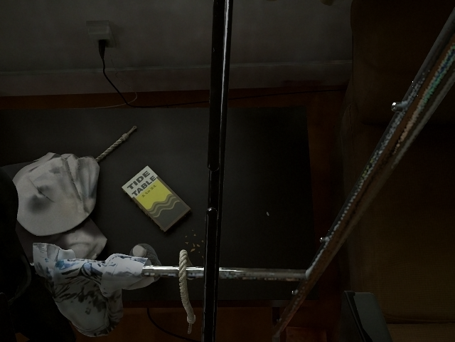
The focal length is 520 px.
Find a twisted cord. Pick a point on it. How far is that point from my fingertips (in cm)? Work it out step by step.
Where the fingertips would meet: pixel (178, 290), depth ≈ 14.6 cm
Twisted cord: pixel (107, 152), depth ≈ 146.3 cm
Ahead = object depth − fingertip depth = 146.3 − 14.6 = 131.7 cm
Right of the fingertips ≈ -32.2 cm
Down from the fingertips ≈ -8.6 cm
Distance = √(ahead² + right² + down²) = √(131.7² + (-32.2)² + (-8.6)²) = 135.9 cm
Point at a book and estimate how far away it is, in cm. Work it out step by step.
Position in the image: (162, 209)
Edge pixels: (133, 176), (179, 222)
Apparent size = √((179 − 133)² + (222 − 176)²) = 65 px
Real size ≈ 18.2 cm
Depth = focal length × real size ÷ apparent size = 520 × 18.2 ÷ 65 = 145.6 cm
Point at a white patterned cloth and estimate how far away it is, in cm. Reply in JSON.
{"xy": [82, 302], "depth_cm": 105.8}
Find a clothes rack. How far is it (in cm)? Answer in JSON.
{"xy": [417, 109], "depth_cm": 38.9}
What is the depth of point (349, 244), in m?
1.420
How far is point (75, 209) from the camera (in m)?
1.342
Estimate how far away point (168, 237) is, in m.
1.368
